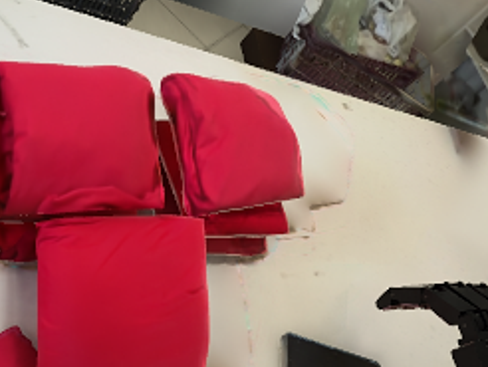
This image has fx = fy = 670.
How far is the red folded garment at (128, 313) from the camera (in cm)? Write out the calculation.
True span ~ 18.2 cm
Endpoints: (38, 313), (210, 313)
Apparent span = 210 - 38 = 172 px
Depth = focal length * true span / apparent span = 670 * 18.2 / 172 = 70.9 cm
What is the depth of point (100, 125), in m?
0.754
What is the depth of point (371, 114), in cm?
139.3
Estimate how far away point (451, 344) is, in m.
1.108
